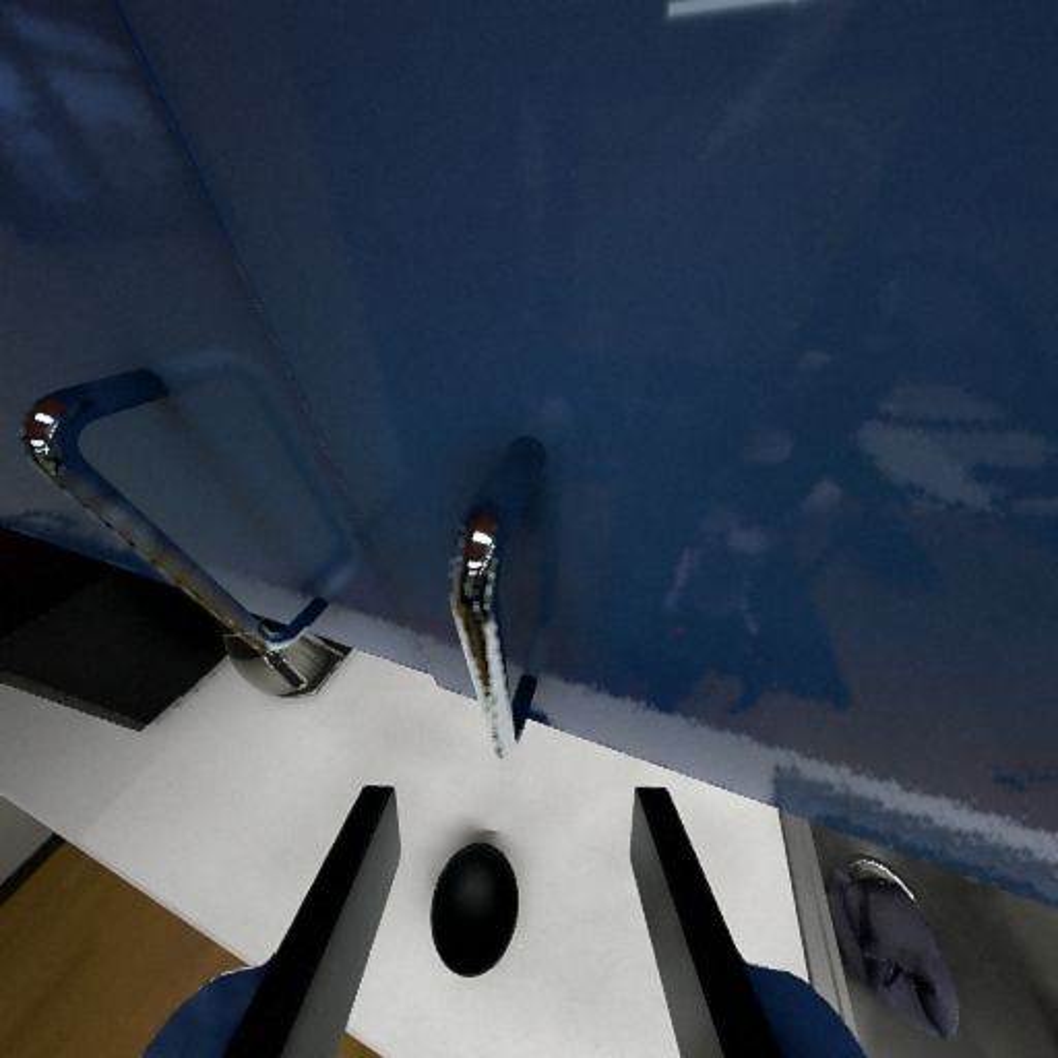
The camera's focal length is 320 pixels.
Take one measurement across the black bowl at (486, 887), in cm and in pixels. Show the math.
True size ~ 12.4 cm
Edge pixels: (429, 910), (518, 910)
Apparent size = 518 - 429 = 89 px
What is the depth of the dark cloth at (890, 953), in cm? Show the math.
True size ~ 13.3 cm
Edge pixels: (853, 972), (931, 933)
Apparent size = sqrt((931 - 853)**2 + (972 - 933)**2) = 87 px
Distance = focal length * true size / apparent size = 320 * 13.3 / 87 = 48.9 cm
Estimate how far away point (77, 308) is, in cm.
7.7
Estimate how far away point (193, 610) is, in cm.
65.9
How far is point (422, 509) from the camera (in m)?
0.080
